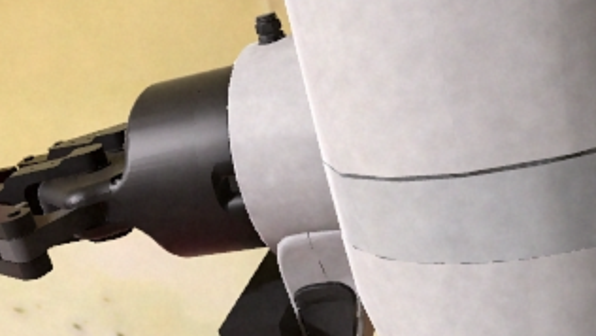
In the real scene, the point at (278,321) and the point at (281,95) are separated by 0.086 m, point to point.
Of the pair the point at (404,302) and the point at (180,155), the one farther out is the point at (180,155).
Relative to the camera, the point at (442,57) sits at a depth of 0.149 m.
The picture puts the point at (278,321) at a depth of 0.289 m.
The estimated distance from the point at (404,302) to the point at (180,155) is 0.133 m.
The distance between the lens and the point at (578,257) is 0.153 m.
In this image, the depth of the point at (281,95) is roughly 0.266 m.
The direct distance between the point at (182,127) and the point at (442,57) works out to 0.155 m.
